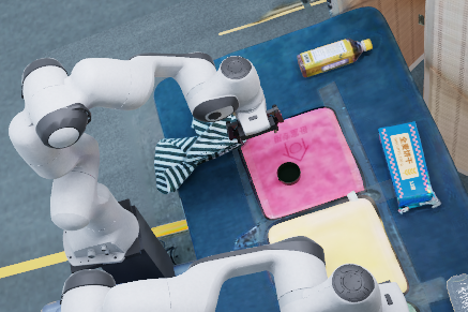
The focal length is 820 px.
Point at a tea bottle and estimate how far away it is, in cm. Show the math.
Location: (352, 52)
Opposite edges: (299, 66), (364, 45)
Size in the image = √((364 − 299)² + (66 − 45)²) = 68 px
Real size ≈ 19.6 cm
Distance = focal length × real size / size in the image = 820 × 19.6 / 68 = 236.4 cm
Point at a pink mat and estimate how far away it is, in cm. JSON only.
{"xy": [335, 162], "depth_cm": 225.0}
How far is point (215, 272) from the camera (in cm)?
146.4
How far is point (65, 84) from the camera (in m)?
1.770
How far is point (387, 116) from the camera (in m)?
2.282
